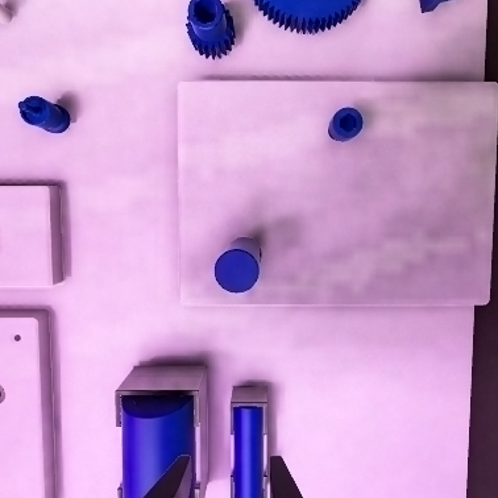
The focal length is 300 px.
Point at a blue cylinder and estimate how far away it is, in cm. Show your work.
Position in the image: (239, 254)
Endpoints: (214, 265), (259, 265)
Span in pixels = 259 - 214 = 45 px
True span ~ 1.6 cm
Depth = focal length * true span / span in pixels = 300 * 1.6 / 45 = 10.7 cm
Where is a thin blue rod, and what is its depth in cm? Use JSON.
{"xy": [245, 438], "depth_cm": 14.5}
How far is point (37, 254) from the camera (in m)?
0.146
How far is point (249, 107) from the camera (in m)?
0.137
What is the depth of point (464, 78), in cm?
15.0
